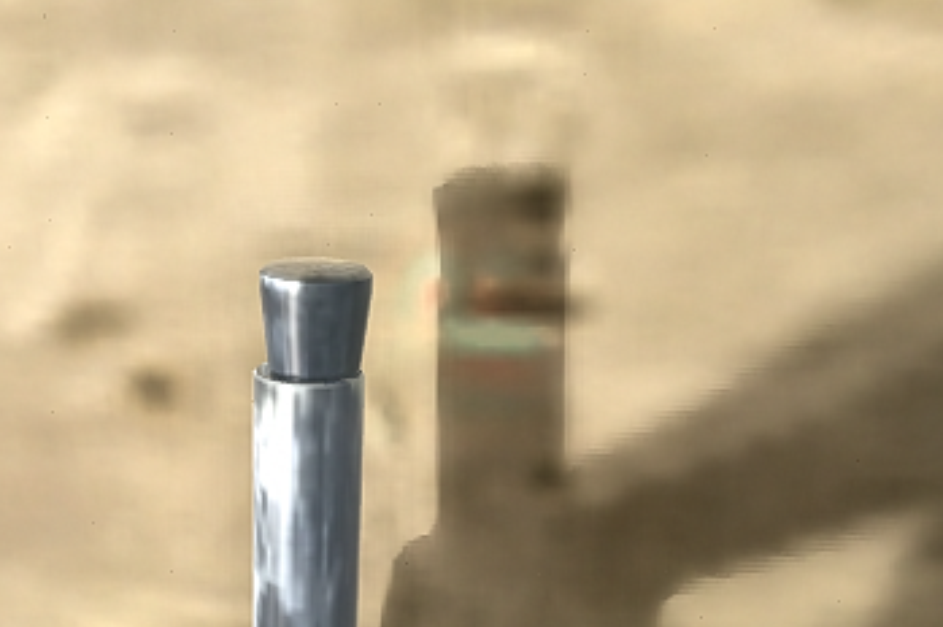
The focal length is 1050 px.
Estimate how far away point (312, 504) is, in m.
0.088
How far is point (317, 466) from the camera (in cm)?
8.7
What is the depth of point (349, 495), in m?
0.090
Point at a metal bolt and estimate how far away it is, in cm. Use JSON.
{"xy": [293, 290], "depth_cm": 8.4}
